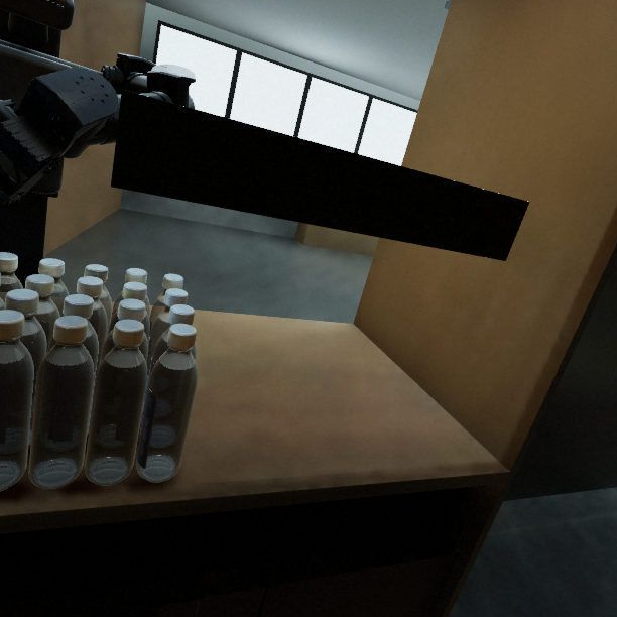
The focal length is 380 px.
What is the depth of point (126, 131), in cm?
33.7
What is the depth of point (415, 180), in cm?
44.4
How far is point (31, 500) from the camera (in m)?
0.426
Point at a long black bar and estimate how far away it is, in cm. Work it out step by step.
Position in the image: (273, 189)
Opposite edges: (304, 223), (326, 145)
Apparent size = √((326 - 304)² + (223 - 145)²) = 81 px
True size ≈ 8.4 cm
Depth = focal length · true size / apparent size = 380 · 8.4 / 81 = 39.4 cm
